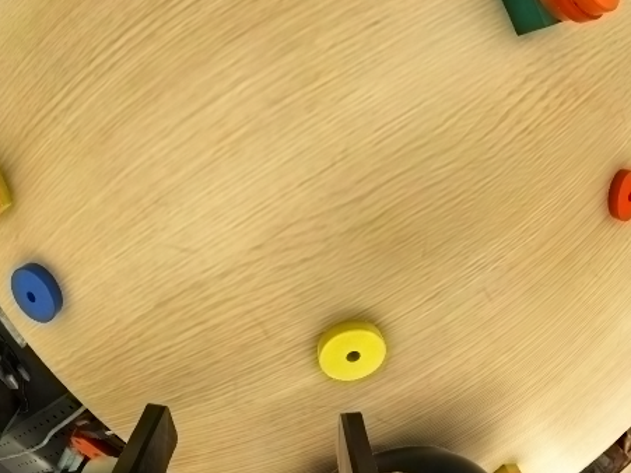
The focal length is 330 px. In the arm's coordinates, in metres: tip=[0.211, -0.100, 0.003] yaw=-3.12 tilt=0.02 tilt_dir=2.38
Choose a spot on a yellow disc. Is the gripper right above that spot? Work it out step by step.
Yellow disc: at (354, 342)
Spot straight below the gripper: (263, 322)
Gap right in the image ≈ 0.047 m
Gap up in the image ≈ -0.007 m
Image right, in the arm's axes = (cos(yaw), sin(yaw)) = (cos(-3.12), sin(-3.12)) = (-1.000, -0.022)
Image up, in the arm's axes = (-sin(yaw), cos(yaw)) = (0.022, -1.000)
Move = gap right × image right + gap up × image up = 0.047 × (-1.000, -0.022) + (-0.007) × (0.022, -1.000) = (-0.047, 0.006) m
Target = tip + move = (0.211, -0.100) + (-0.047, 0.006) = (0.164, -0.094) m
Length of the move = √((-0.047)² + 0.006²) = 0.047 m
Lined up (within 0.02 m)? 0.047 ≥ 0.02, so no
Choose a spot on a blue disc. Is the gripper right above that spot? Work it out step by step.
Blue disc: at (44, 301)
Spot straight below the gripper: (263, 322)
Gap right in the image ≈ -0.129 m
Gap up in the image ≈ 0.007 m
Image right, in the arm's axes = (cos(yaw), sin(yaw)) = (cos(-3.12), sin(-3.12)) = (-1.000, -0.022)
Image up, in the arm's axes = (-sin(yaw), cos(yaw)) = (0.022, -1.000)
Move = gap right × image right + gap up × image up = -0.129 × (-1.000, -0.022) + 0.007 × (0.022, -1.000) = (0.129, -0.004) m
Target = tip + move = (0.211, -0.100) + (0.129, -0.004) = (0.340, -0.104) m
Length of the move = √(0.129² + (-0.004)²) = 0.129 m
Lined up (within 0.02 m)? 0.129 ≥ 0.02, so no
